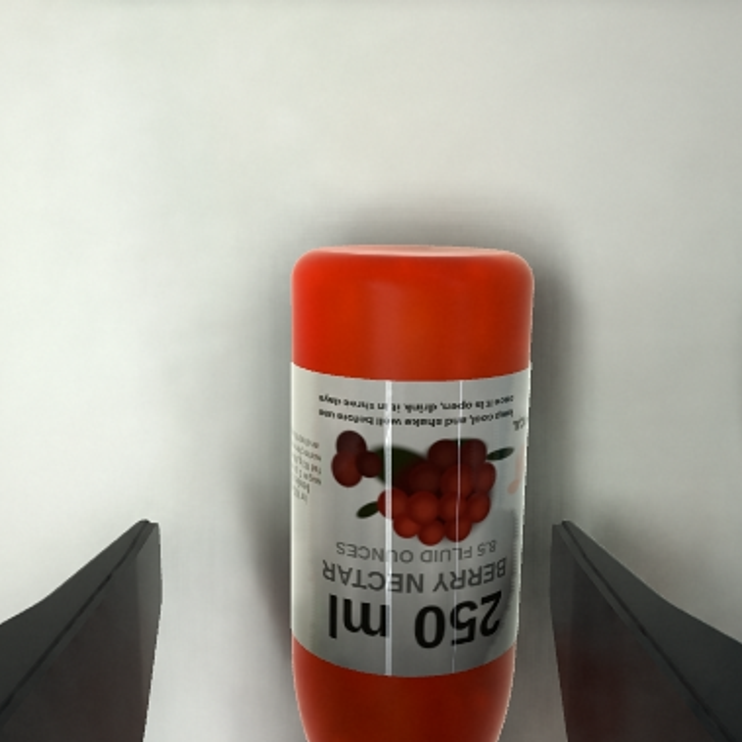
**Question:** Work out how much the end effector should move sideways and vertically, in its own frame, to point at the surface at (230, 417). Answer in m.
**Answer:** Shift 0.020 meters to the left and 0.015 meters up.

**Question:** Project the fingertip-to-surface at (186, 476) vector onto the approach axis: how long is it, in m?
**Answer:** Something like 0.025 meters.

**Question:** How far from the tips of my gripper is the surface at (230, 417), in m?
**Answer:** It's 0.034 meters.

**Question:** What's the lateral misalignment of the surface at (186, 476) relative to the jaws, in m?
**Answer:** I'd say 0.027 meters to the left.

